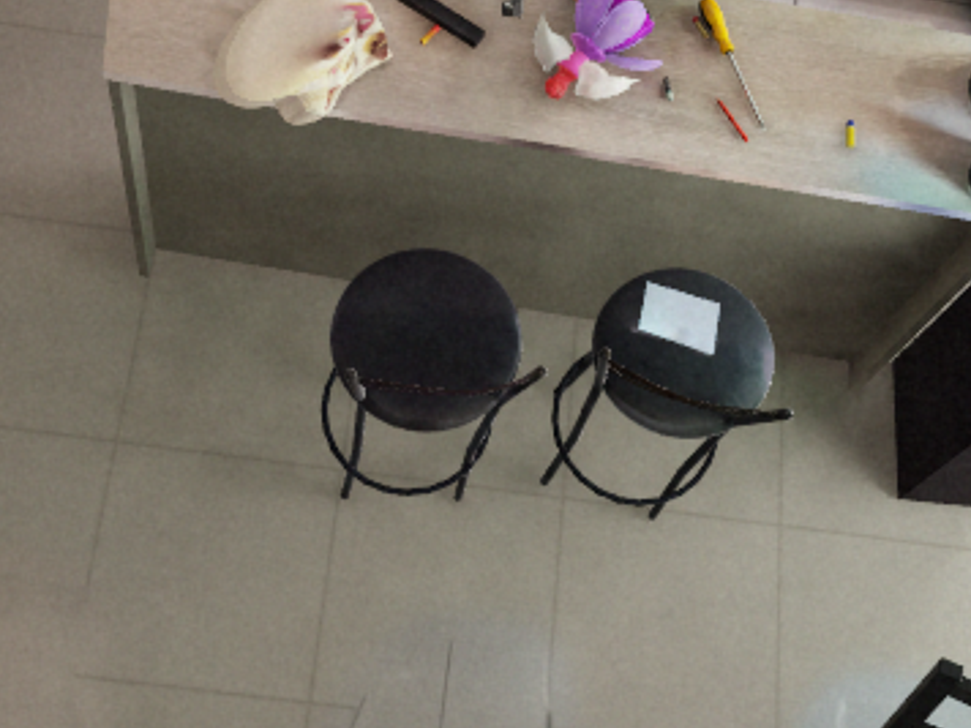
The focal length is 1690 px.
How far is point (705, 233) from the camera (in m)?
3.355
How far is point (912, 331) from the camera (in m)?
3.489
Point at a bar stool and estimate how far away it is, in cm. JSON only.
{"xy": [465, 364], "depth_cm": 298.0}
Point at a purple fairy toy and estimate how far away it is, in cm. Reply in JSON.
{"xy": [609, 6], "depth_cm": 285.1}
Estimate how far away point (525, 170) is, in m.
3.206
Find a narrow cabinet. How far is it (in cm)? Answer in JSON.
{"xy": [961, 437], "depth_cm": 341.2}
